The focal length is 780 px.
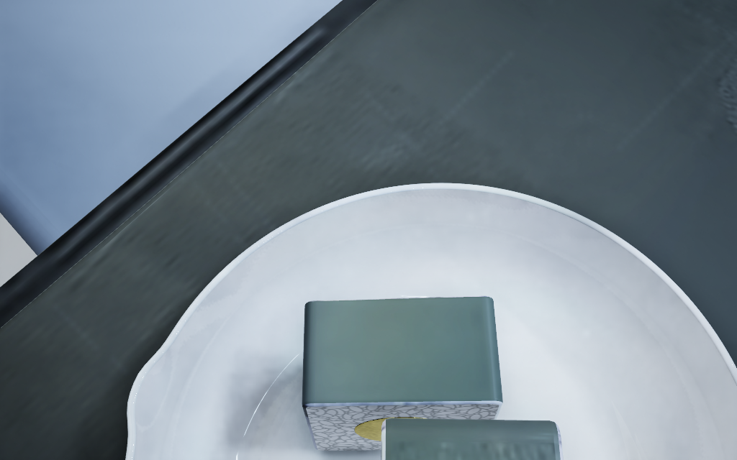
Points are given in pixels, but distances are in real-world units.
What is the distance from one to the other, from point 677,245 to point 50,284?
0.157 metres

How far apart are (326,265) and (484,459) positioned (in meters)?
0.097

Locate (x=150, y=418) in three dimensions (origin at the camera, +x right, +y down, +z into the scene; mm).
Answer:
(-42, 37, 152)

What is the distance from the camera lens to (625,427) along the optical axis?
17.0cm

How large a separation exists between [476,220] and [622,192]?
0.051 m

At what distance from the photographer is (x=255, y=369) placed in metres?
0.176

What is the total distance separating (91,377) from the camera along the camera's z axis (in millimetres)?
183

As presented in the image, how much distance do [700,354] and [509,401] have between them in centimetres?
4.2

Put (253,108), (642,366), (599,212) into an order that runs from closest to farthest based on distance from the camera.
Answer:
(642,366) < (599,212) < (253,108)

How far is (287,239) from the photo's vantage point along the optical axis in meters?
0.168

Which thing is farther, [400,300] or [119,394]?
[119,394]

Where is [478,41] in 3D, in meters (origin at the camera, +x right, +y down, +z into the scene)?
(0.032, -0.056, 0.231)

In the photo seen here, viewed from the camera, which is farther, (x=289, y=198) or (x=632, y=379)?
(x=289, y=198)

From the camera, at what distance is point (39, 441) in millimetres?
176

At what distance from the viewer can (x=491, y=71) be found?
225 millimetres

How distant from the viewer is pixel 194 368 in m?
0.165

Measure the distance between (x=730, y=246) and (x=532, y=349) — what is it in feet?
0.197

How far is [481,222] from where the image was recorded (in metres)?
0.177

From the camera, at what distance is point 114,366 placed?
7.24 inches

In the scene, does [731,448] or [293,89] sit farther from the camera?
[293,89]

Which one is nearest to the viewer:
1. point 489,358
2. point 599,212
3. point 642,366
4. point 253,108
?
point 489,358

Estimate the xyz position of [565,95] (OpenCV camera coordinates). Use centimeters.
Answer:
(5.5, -3.8, 22.1)

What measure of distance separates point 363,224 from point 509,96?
7.1 cm
